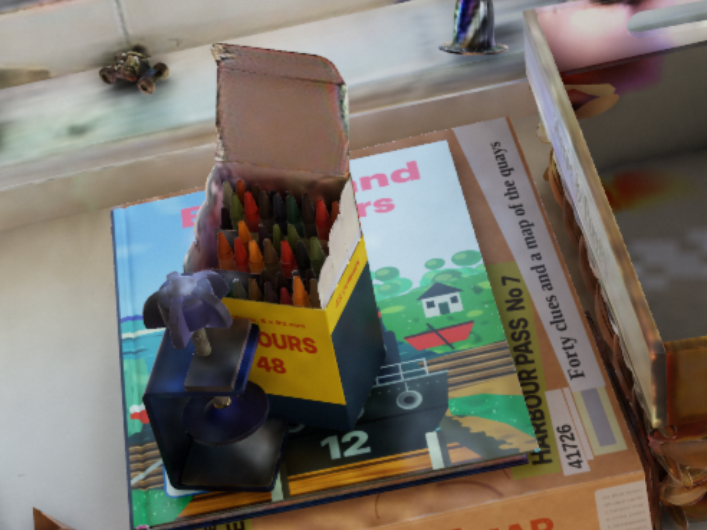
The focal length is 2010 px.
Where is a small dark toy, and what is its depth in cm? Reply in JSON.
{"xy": [151, 75], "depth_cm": 126.5}
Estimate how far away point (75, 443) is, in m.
1.141
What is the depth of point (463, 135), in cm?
119.4
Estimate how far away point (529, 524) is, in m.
0.977
